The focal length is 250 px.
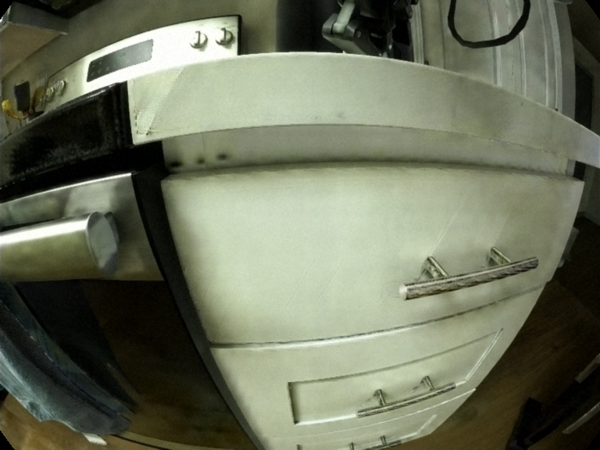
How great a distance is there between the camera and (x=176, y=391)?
0.713 feet

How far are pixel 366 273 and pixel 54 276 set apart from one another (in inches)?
8.37

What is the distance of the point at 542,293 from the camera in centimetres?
103.3

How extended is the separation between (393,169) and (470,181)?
69 millimetres

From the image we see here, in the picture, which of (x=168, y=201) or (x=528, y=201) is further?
(x=528, y=201)

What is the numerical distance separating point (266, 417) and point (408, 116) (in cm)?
38.1

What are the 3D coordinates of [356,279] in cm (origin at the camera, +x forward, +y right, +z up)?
(18.1, 4.2, -4.1)

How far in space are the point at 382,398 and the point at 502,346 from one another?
0.765 ft

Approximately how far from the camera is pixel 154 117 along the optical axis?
11.0cm

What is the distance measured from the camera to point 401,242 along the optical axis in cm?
17.1

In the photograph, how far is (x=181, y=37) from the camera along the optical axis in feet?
1.582

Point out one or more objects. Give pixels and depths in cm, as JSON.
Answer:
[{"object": "cabinet drawer", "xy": [369, 380], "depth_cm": 26.5}, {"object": "grey blue towel", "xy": [94, 416], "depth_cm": 17.9}]

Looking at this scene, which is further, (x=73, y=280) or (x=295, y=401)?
(x=295, y=401)

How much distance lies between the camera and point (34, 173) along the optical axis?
0.101m

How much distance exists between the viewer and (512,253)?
0.627 ft

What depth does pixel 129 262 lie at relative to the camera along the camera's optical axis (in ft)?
0.457

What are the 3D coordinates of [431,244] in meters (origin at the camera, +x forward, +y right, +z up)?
(0.174, 0.101, -0.015)

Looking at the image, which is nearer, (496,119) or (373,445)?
(496,119)
